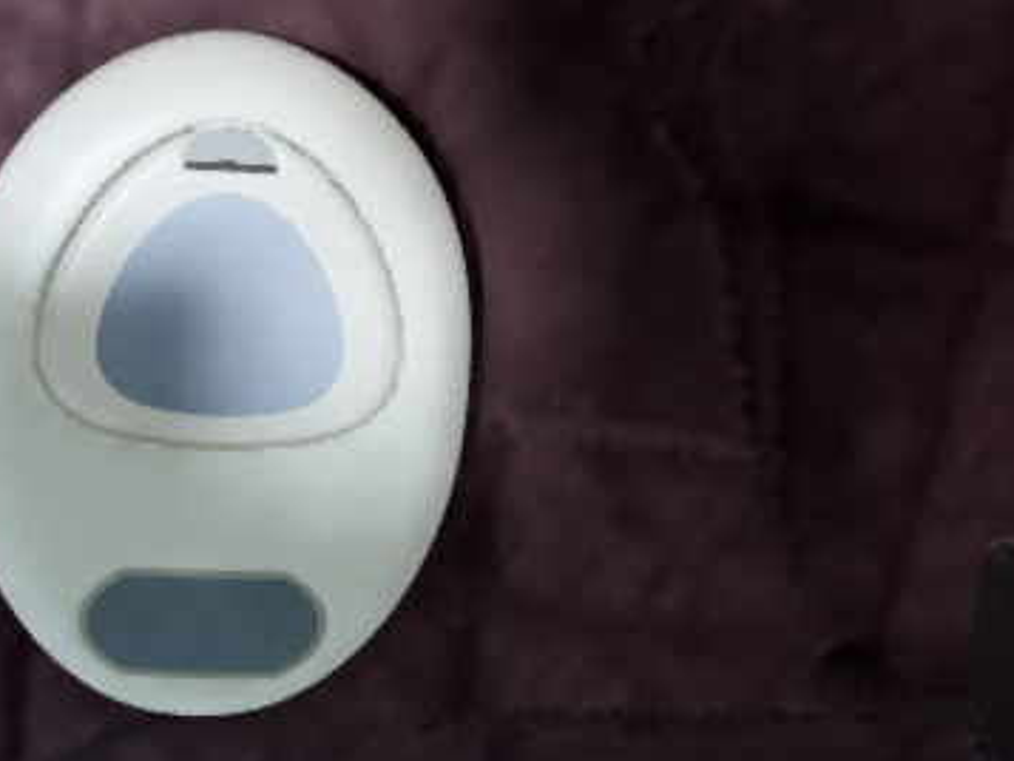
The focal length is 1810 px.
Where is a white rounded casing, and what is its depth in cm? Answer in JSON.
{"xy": [177, 265], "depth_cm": 17.9}
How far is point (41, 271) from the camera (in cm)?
17.9
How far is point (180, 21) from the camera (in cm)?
19.1
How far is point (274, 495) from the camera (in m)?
0.188
